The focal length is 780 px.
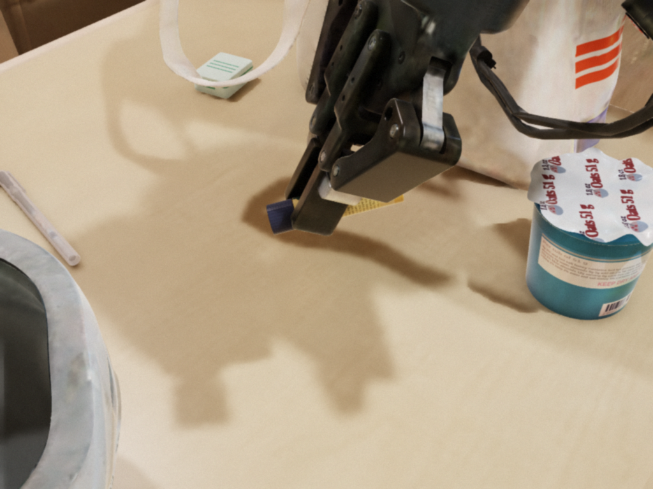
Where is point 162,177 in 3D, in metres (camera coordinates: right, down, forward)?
(-0.140, -0.057, 0.665)

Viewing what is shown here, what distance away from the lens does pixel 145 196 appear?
25.45 inches

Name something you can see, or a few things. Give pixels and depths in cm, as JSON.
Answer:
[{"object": "oatmeal cup", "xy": [611, 246], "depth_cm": 48.4}, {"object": "slim translucent stick", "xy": [60, 242], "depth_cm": 58.8}]

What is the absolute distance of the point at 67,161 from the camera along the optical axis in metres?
0.685

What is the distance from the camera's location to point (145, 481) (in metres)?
0.446

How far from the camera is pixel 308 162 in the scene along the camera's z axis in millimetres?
372

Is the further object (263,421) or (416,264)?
(416,264)

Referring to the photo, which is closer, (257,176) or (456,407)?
(456,407)

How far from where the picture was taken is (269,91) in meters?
0.772

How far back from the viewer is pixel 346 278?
1.871 ft

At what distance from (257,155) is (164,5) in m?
0.153

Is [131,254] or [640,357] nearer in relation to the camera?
[640,357]

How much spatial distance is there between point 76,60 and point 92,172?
0.688ft

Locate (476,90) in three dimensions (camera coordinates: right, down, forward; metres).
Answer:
(0.114, -0.117, 0.592)

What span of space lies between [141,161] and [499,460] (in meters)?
0.403

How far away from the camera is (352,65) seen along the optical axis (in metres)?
0.342

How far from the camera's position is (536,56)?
0.578 meters

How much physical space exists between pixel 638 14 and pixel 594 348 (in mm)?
278
